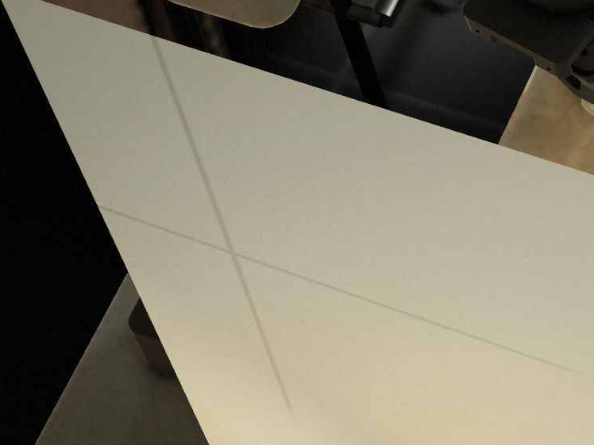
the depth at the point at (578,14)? 1.02 metres
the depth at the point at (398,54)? 2.15 metres
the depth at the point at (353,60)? 1.99 metres
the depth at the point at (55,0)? 1.33 metres
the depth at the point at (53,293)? 2.08 metres
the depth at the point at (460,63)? 2.14 metres
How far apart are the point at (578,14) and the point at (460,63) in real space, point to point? 1.12 metres
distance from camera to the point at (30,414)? 2.02 metres
